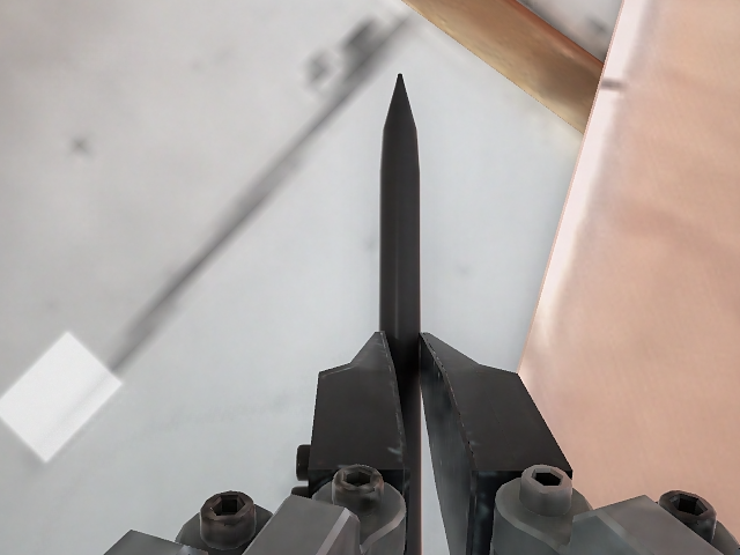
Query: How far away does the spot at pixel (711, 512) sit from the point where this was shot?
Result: Roughly 6.0 cm.
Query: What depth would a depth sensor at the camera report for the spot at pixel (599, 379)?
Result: Looks like 16.5 cm.
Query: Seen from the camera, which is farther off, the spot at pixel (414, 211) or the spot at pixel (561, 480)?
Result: the spot at pixel (414, 211)
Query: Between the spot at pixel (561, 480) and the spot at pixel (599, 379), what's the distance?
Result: That's roughly 10.7 cm.
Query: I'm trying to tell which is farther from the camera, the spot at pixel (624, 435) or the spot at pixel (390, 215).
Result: It's the spot at pixel (624, 435).
